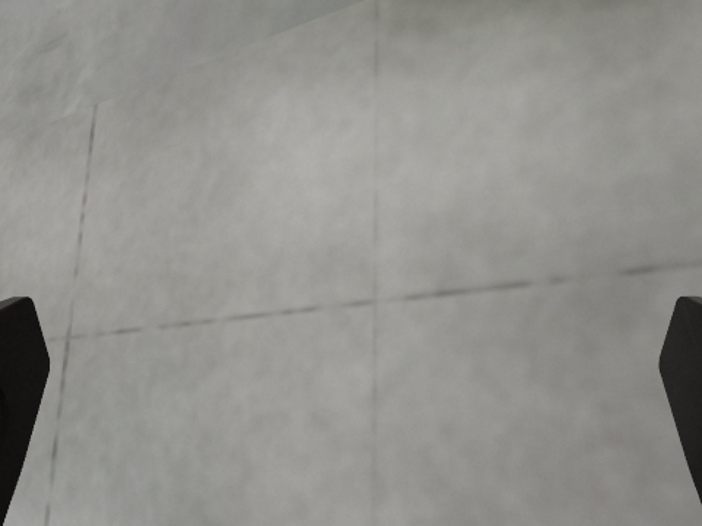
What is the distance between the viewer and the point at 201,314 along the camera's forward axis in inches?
26.01

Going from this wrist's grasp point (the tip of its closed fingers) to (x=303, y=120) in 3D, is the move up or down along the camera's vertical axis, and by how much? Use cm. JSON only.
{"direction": "up", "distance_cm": 14.1}

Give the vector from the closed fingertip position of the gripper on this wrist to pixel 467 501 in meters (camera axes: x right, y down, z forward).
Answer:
(0.078, 0.152, 0.369)

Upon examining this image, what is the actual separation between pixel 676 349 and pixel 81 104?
2.818 ft

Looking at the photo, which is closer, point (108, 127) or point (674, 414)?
point (674, 414)

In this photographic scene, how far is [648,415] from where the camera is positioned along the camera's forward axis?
431 mm

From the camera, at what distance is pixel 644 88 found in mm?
477

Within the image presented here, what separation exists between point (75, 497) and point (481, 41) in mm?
573

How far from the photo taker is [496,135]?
0.531m

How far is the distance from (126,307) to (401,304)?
0.323m

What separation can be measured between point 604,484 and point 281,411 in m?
0.260

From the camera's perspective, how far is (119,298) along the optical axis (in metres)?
0.732

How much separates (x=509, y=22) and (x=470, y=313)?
0.228m

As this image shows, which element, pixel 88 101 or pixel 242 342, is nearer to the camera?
pixel 242 342

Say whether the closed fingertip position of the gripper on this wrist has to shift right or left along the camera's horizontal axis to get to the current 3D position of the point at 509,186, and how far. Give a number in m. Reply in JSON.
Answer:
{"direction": "right", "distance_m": 0.115}

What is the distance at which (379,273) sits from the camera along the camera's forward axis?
1.841 feet

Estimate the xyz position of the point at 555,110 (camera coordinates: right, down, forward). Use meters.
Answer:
(0.147, -0.110, 0.510)

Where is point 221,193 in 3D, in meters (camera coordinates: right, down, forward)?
(-0.125, -0.067, 0.682)

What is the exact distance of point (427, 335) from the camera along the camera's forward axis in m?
0.525

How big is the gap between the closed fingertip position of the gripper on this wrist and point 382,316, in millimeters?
441

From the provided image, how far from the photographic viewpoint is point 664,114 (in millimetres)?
466

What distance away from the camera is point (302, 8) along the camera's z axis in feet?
2.225

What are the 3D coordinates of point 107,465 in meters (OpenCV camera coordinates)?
(-0.237, 0.197, 0.685)

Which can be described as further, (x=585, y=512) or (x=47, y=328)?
(x=47, y=328)

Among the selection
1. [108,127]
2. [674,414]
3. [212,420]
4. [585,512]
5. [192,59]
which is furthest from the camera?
[108,127]

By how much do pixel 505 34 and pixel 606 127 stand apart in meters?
0.118

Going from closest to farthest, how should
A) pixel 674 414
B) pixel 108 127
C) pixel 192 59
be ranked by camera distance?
pixel 674 414
pixel 192 59
pixel 108 127
